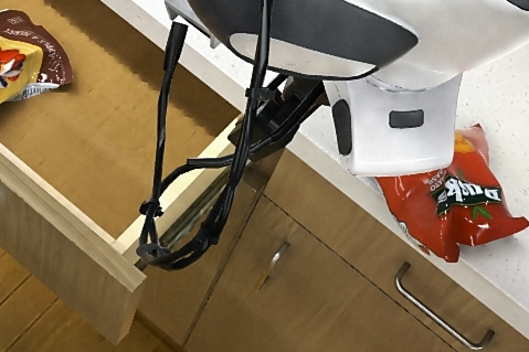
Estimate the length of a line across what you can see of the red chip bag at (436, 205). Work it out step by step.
Real span ≈ 9.3 cm
Edge pixels: (397, 226), (495, 176)
Apparent span = √((495 - 397)² + (226 - 176)²) = 110 px
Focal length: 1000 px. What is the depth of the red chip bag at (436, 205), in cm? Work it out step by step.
Distance from the camera = focal length × real span / apparent span = 1000 × 9.3 / 110 = 84.5 cm
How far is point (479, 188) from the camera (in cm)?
81.3
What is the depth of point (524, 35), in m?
0.45
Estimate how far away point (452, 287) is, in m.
0.95
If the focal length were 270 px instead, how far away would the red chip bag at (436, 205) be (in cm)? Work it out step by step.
Distance from the camera = focal length × real span / apparent span = 270 × 9.3 / 110 = 22.8 cm
